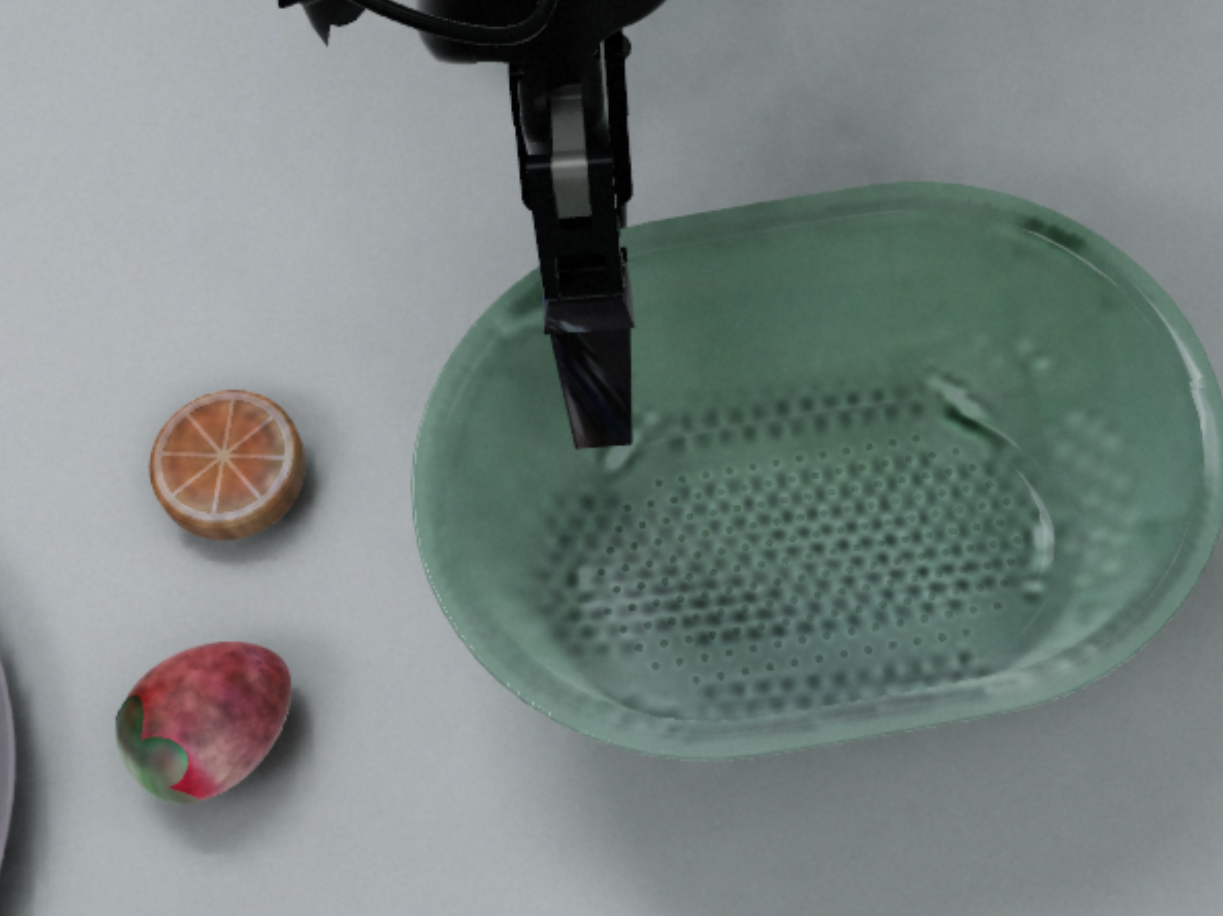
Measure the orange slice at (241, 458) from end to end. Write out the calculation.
Physical size ≈ 5.5 cm
Opposite edges: (158, 500), (296, 431)
Size in pixels = √((296 - 158)² + (500 - 431)²) = 154 px
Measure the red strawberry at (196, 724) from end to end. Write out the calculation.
Physical size ≈ 6.1 cm
Opposite edges: (138, 782), (271, 650)
Size in pixels = √((271 - 138)² + (782 - 650)²) = 187 px
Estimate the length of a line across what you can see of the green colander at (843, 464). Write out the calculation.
Physical size ≈ 26.1 cm
Opposite edges: (416, 539), (1222, 399)
Size in pixels = √((1222 - 416)² + (539 - 399)²) = 818 px
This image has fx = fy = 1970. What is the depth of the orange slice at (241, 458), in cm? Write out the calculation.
Depth = focal length · physical size / size in pixels = 1970 · 5.5 / 154 = 70.4 cm
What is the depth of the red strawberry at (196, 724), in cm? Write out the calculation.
Depth = focal length · physical size / size in pixels = 1970 · 6.1 / 187 = 64.3 cm
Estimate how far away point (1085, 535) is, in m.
0.698
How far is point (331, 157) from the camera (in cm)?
81.2
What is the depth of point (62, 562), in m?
0.730
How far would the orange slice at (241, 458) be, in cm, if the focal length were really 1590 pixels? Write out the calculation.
Depth = focal length · physical size / size in pixels = 1590 · 5.5 / 154 = 56.8 cm
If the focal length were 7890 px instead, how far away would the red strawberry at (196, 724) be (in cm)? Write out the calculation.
Depth = focal length · physical size / size in pixels = 7890 · 6.1 / 187 = 257.4 cm
